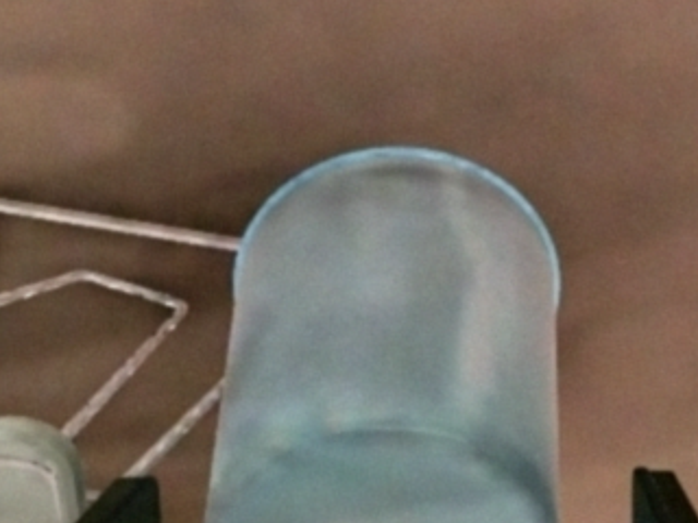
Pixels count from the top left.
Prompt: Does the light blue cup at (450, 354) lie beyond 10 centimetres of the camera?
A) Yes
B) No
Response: A

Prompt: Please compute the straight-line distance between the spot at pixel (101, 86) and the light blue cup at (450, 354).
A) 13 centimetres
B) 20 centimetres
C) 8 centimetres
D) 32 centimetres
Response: B

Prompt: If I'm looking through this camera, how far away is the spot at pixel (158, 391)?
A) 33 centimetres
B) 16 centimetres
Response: A

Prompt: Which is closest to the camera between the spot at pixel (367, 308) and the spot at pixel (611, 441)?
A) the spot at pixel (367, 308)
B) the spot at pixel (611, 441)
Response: A

